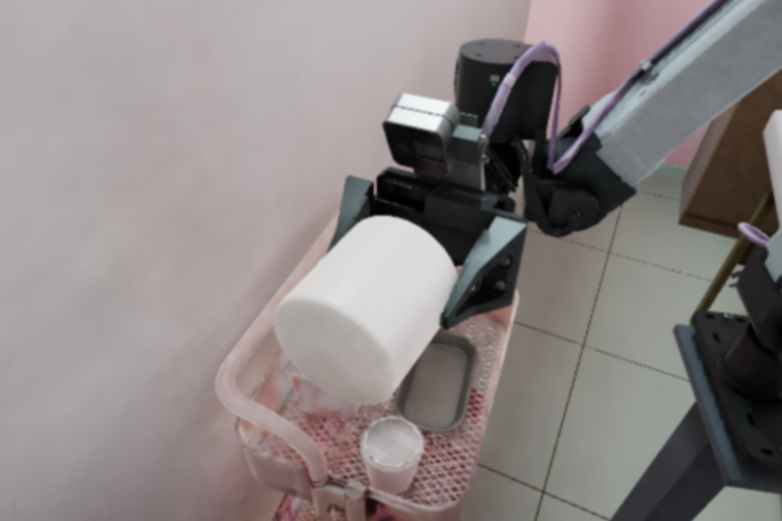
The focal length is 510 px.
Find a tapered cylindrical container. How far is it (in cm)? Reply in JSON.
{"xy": [397, 461], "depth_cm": 60.4}
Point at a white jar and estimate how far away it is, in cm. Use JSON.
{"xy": [400, 267], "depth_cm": 28.0}
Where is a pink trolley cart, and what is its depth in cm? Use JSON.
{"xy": [443, 518], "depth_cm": 58.1}
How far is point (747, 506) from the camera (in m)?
1.389
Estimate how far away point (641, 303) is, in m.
1.972
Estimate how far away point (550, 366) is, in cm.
172.6
